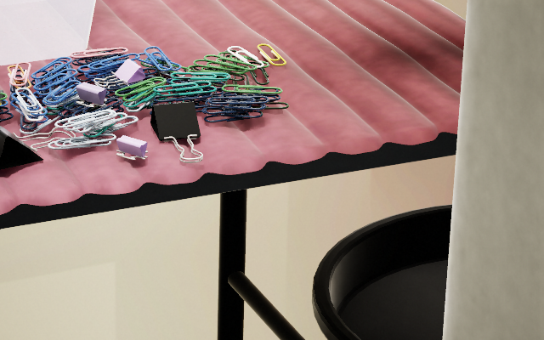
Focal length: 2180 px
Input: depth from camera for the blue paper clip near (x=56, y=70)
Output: ~105.3 cm
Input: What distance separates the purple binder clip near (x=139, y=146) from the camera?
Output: ~98.7 cm
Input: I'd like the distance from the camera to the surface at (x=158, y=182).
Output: ~98.3 cm
